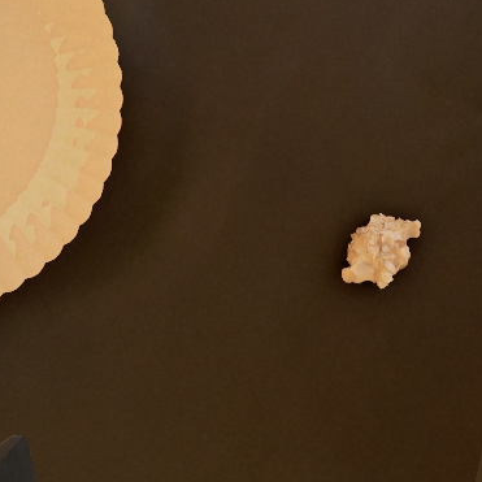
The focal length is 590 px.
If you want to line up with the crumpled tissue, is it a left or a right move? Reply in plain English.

I'd say right.

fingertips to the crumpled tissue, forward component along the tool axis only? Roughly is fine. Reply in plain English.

Approximately 14 centimeters.

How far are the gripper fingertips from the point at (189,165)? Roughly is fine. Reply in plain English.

18 centimeters, roughly.

